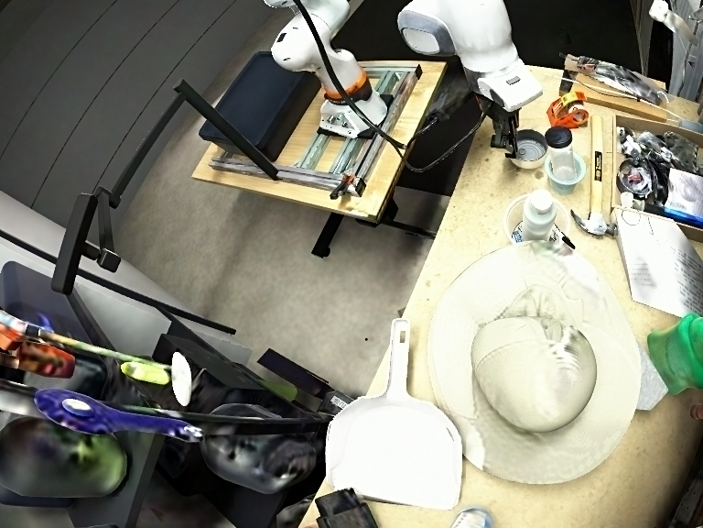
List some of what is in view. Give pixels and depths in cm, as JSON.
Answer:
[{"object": "white dustpan", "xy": [389, 444], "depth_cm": 57.4}, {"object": "sun hat", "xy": [554, 388], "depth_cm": 37.6}, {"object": "white leaflet", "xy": [643, 238], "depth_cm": 47.4}, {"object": "purple utensil", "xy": [59, 411], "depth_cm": 31.3}, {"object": "wooden handled hammer", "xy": [596, 222], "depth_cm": 53.3}, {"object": "orange tape dispenser", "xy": [568, 115], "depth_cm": 60.1}]

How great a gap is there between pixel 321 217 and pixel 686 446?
1.944 metres

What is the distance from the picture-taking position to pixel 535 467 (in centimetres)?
41.5

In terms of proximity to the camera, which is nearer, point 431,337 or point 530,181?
point 431,337

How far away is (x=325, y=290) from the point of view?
185.4 cm

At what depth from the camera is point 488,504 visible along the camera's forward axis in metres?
0.462

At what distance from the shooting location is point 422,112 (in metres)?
0.984

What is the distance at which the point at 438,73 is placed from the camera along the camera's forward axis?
1018 millimetres

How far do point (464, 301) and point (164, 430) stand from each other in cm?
53.4

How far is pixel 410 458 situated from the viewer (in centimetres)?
54.8

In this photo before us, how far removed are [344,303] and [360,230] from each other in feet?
1.347

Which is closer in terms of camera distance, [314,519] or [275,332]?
[314,519]

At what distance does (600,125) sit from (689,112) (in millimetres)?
281

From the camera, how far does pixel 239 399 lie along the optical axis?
0.984m

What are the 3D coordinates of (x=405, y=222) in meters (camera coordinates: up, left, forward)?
(0.216, -0.277, 1.815)

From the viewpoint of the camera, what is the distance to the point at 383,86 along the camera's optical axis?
103.7 centimetres

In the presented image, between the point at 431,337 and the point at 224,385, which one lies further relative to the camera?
the point at 224,385

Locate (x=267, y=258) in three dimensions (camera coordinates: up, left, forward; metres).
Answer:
(0.036, 0.507, 2.105)
